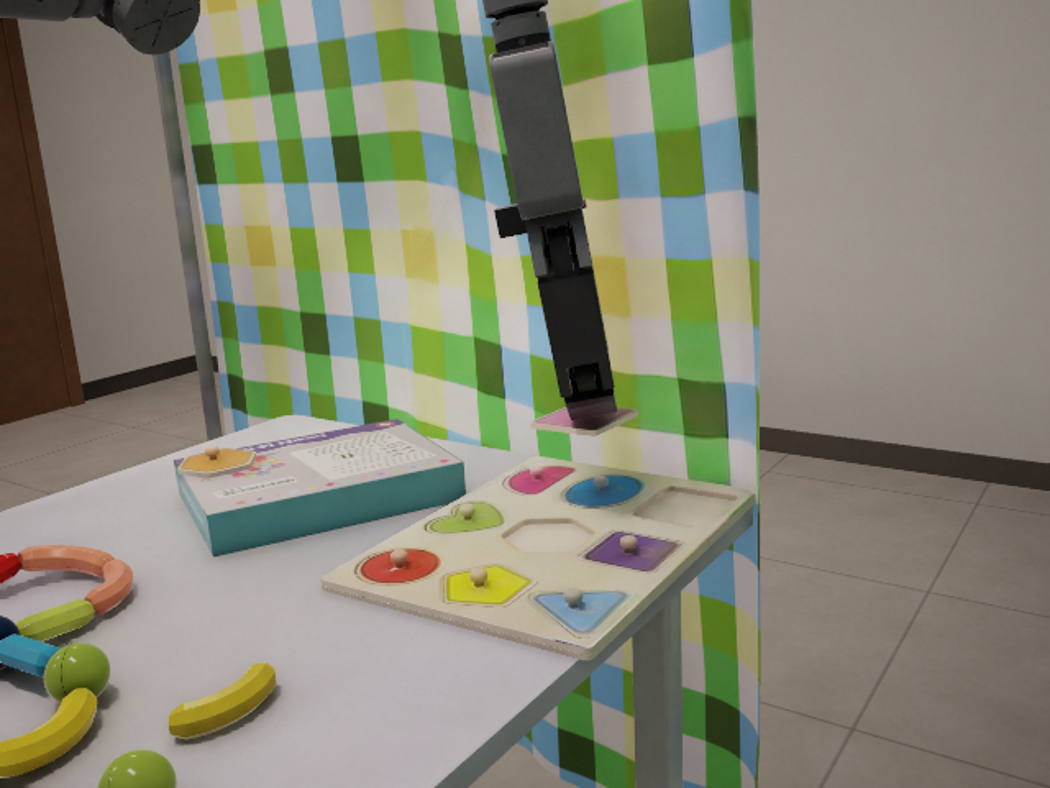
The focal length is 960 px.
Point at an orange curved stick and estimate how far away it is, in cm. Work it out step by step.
Location: (41, 554)
Edges: (16, 555), (104, 563)
Size in the image = sqrt((104 - 16)^2 + (563 - 555)^2) = 88 px
True size: about 6.5 cm
Depth = focal length * true size / size in the image = 960 * 6.5 / 88 = 70.9 cm
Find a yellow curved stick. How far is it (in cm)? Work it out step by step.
Location: (200, 714)
Edges: (170, 733), (275, 676)
Size in the image = sqrt((275 - 170)^2 + (733 - 676)^2) = 119 px
True size: about 6.4 cm
Depth = focal length * true size / size in the image = 960 * 6.4 / 119 = 51.6 cm
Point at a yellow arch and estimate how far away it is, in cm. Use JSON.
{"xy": [35, 754], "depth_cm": 49.6}
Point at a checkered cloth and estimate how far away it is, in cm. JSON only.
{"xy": [748, 54], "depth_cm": 68.2}
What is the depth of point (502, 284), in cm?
102.3
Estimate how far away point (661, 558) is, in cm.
69.5
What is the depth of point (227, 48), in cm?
124.4
